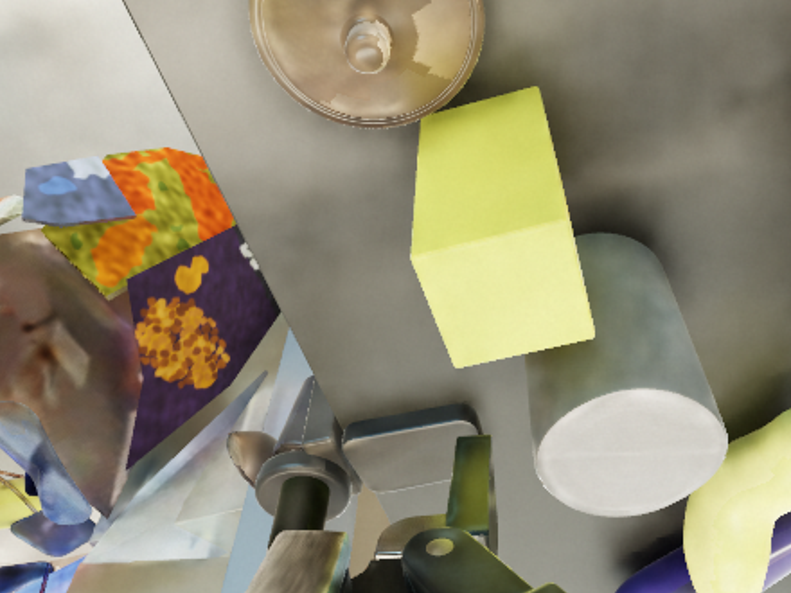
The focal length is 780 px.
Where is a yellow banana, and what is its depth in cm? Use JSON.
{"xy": [730, 584], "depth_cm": 25.5}
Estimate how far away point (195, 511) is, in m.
0.838
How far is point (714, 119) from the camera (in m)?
0.195
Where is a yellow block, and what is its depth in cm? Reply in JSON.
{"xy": [500, 159], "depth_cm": 16.3}
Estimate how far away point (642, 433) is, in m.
0.174
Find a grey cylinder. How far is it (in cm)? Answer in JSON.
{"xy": [640, 414], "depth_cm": 17.0}
